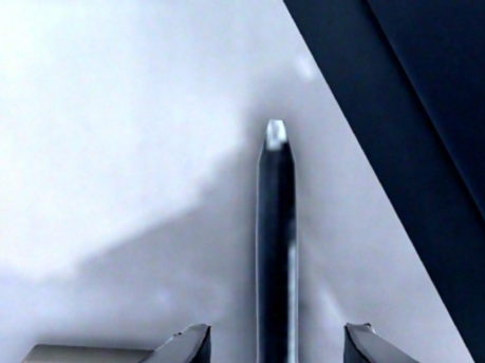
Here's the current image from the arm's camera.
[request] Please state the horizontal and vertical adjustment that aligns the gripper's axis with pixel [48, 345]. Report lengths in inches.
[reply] left 2.2, then down 0.5
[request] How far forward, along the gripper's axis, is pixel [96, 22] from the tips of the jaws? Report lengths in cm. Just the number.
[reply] 2.7
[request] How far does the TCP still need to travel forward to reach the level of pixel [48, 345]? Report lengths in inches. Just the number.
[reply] 0.8
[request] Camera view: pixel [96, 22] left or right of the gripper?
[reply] left
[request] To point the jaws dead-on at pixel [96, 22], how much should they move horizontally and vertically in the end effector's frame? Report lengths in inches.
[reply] left 1.5, then up 2.4
